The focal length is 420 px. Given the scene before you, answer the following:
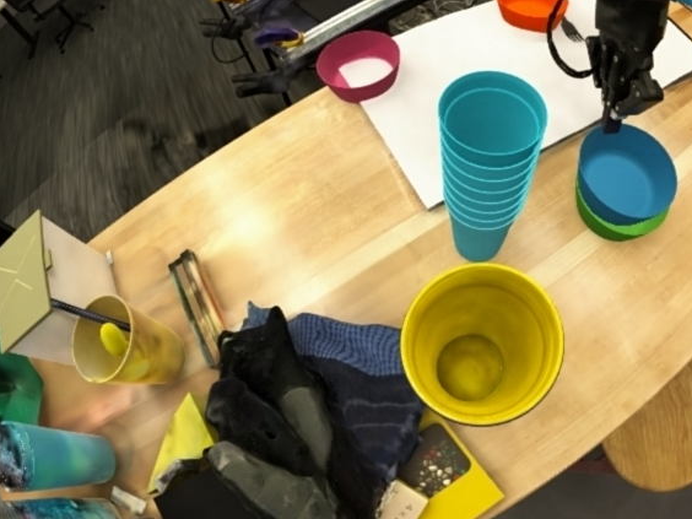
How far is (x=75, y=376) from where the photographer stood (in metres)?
0.529

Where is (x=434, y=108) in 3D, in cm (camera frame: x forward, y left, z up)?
(53.3, -11.9, 20.2)

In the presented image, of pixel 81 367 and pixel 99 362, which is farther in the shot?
pixel 99 362

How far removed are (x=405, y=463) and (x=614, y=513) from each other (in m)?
1.264

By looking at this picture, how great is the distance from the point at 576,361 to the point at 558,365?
0.249 meters

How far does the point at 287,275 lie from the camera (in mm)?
505

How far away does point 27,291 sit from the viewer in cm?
40.5

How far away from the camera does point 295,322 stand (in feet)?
1.451

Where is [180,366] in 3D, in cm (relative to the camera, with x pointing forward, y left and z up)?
(48.6, 20.4, -13.3)

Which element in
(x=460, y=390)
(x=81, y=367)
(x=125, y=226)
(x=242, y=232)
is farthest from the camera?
(x=125, y=226)

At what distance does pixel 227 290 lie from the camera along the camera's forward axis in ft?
1.696

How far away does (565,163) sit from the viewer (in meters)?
0.470

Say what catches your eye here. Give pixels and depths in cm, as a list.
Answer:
- blue bowl (648,183): 39.5 cm
- yellow cup (509,353): 30.7 cm
- turquoise cup (498,113): 29.8 cm
- black bag (331,497): 33.5 cm

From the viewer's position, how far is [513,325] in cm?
27.1

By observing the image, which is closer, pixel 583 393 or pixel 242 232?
pixel 583 393

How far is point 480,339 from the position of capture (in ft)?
1.131

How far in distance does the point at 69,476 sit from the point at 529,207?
2.081 ft

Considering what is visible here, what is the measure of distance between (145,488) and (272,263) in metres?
0.344
